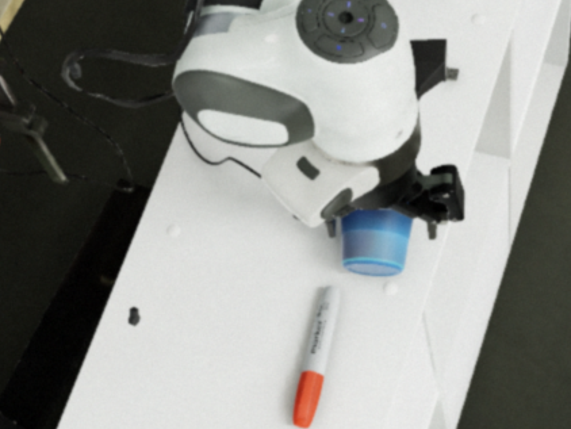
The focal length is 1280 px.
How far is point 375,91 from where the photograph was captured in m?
0.899

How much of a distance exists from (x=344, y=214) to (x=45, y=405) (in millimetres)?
801

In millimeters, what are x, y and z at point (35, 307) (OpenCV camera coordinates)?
(-379, 142, 1926)

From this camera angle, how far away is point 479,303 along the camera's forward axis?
1.654 m

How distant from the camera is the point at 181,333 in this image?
1.218m

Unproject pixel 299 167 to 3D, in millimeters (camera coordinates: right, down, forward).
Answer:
(11, -37, 1004)

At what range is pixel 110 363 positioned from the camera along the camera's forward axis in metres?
1.218

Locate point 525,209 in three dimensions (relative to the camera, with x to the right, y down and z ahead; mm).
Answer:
(346, -8, 1862)

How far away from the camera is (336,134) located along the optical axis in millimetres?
954

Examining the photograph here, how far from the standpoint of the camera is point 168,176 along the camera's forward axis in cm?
128.5

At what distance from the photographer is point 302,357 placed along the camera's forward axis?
1189 mm

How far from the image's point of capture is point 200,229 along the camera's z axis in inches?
49.48

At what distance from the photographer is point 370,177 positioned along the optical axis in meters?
0.997
